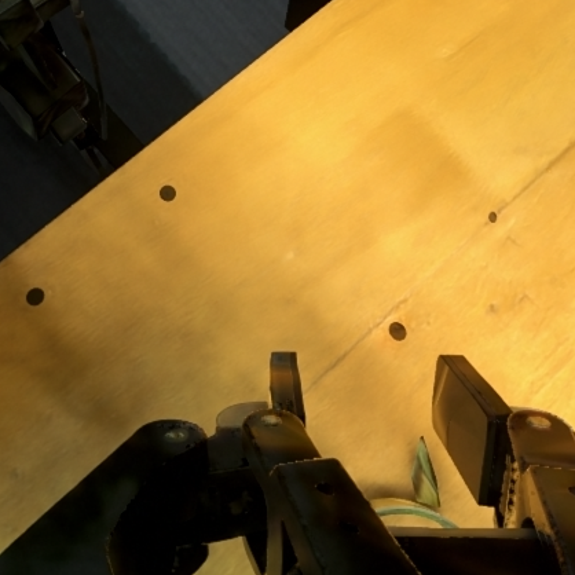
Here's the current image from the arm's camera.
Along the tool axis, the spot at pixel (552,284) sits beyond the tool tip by 14 cm.
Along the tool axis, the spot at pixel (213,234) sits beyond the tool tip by 14 cm.
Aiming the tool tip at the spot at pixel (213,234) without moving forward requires 5 cm to the left and 1 cm up.
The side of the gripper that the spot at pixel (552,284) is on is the right.
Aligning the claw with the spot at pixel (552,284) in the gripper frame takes 12 cm to the right and 1 cm down.
